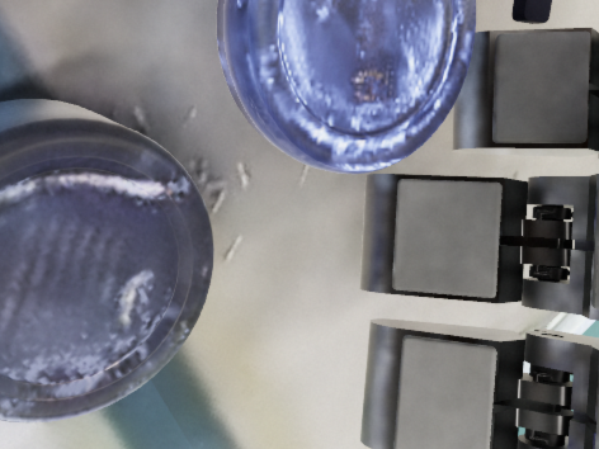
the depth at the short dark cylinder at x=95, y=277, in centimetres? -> 12.3 centimetres
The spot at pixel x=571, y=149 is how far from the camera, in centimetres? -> 15.1 centimetres
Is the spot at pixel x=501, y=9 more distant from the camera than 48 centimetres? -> no
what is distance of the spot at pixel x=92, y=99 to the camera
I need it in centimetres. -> 14.4 centimetres
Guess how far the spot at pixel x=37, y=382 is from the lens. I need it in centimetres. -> 12.2 centimetres
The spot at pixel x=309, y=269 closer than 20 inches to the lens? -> yes
